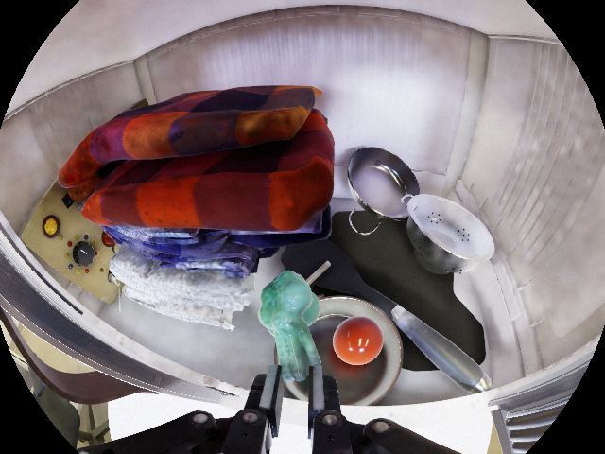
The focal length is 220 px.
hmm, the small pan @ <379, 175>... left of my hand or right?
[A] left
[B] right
B
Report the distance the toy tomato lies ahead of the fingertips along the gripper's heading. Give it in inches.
1.1 inches
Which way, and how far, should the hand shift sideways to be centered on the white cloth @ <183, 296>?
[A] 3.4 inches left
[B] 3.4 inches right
A
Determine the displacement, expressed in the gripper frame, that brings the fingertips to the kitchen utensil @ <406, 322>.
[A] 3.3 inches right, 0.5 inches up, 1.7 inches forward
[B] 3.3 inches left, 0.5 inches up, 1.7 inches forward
A
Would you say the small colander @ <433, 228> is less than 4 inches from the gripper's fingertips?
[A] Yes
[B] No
B
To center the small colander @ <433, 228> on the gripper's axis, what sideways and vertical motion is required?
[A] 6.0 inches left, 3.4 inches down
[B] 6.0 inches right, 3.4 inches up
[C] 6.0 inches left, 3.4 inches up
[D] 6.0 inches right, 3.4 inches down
B
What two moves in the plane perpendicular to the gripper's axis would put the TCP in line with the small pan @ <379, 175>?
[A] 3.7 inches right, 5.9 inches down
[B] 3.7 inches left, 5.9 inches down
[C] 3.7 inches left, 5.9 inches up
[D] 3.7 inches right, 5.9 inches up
D
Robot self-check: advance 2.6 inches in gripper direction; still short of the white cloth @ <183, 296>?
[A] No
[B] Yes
A
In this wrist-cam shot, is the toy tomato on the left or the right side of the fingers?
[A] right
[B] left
A
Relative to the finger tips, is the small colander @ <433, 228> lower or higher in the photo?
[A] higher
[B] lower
A
